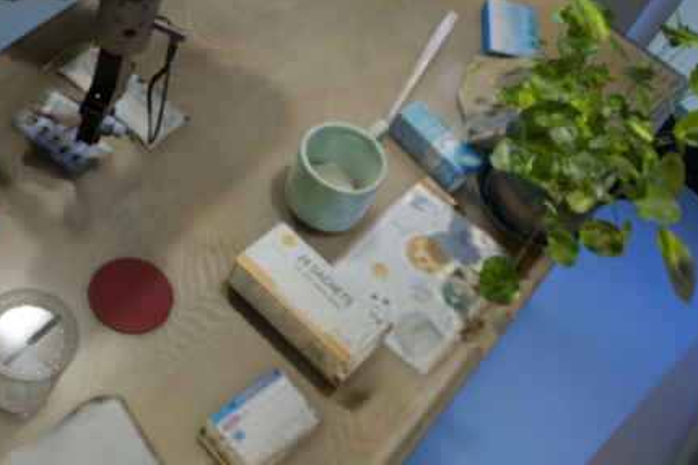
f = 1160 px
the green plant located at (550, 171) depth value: 124 cm
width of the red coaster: 9 cm
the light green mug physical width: 11 cm
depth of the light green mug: 136 cm
